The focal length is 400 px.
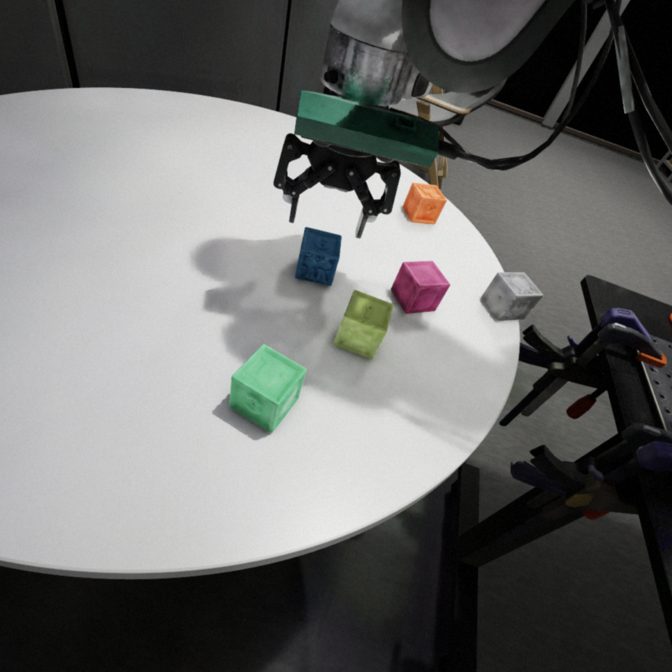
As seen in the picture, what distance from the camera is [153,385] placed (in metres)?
0.406

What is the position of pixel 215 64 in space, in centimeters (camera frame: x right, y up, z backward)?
(-48.0, 108.4, -159.1)

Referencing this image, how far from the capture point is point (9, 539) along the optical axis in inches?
11.53

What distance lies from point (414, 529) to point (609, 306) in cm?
78.3

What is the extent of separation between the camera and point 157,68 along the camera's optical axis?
4.185 ft

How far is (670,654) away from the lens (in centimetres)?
106.8

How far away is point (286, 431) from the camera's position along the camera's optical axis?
0.407m

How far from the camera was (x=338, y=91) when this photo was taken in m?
0.391

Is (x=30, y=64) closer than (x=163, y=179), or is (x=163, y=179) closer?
(x=163, y=179)

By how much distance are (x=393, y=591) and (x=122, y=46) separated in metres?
1.638

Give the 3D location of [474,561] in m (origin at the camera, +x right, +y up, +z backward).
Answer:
(0.336, -0.549, -0.964)

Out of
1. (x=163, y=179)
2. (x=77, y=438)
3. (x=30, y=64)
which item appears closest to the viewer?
(x=77, y=438)

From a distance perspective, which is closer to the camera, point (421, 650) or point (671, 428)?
point (671, 428)

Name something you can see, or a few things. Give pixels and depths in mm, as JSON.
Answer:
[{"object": "olive green block", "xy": [359, 322], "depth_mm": 464}, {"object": "gray block", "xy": [515, 305], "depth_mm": 601}, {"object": "blue block", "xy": [318, 253], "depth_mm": 539}, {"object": "orange block", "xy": [421, 208], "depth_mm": 748}, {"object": "pink block", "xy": [425, 294], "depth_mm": 560}]

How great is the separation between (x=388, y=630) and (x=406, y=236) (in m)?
0.916

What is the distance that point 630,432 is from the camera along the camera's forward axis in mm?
461

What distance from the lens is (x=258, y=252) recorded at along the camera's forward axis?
1.945 ft

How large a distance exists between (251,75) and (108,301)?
6.241 ft
